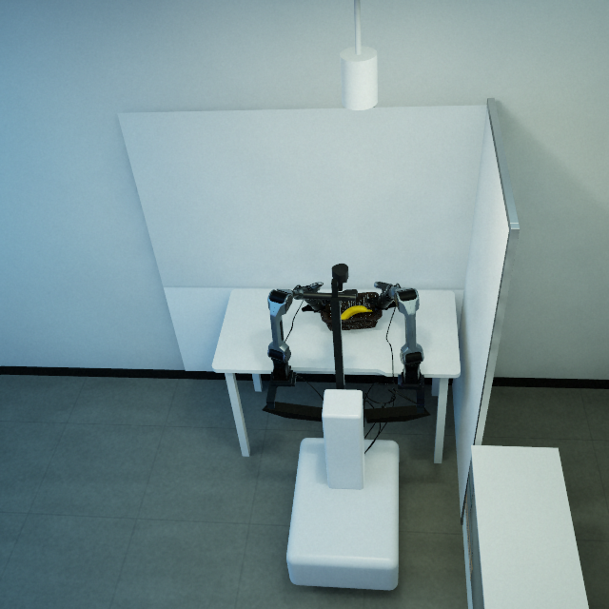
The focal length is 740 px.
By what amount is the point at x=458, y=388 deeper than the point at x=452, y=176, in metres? approx. 0.60 meters
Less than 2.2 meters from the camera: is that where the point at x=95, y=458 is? no
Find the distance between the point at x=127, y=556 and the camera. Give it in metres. approx. 3.71 meters
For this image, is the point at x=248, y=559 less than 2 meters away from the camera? no
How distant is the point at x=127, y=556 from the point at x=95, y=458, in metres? approx. 0.68 meters
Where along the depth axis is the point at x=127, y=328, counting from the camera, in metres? approx. 4.39 meters
